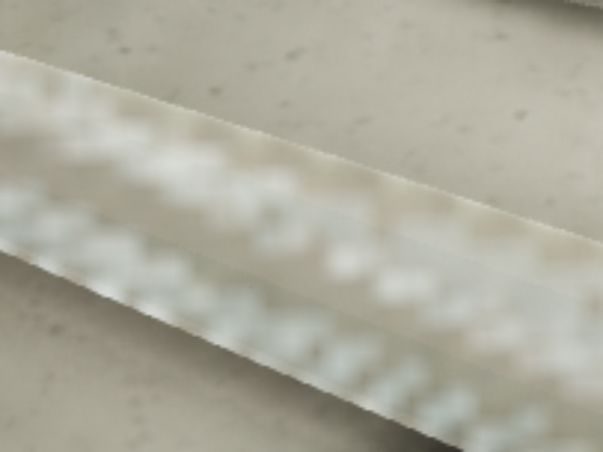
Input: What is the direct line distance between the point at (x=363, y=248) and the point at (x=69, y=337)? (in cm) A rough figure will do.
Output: 9
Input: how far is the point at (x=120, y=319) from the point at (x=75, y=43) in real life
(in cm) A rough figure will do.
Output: 10
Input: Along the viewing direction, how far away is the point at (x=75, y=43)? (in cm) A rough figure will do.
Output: 41
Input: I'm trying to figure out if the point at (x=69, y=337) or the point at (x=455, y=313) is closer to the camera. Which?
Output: point at (x=455, y=313)
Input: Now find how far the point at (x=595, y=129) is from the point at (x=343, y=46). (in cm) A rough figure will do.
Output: 7
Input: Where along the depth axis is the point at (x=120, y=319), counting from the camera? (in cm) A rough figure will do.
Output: 35
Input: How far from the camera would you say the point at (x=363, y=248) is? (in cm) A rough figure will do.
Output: 29
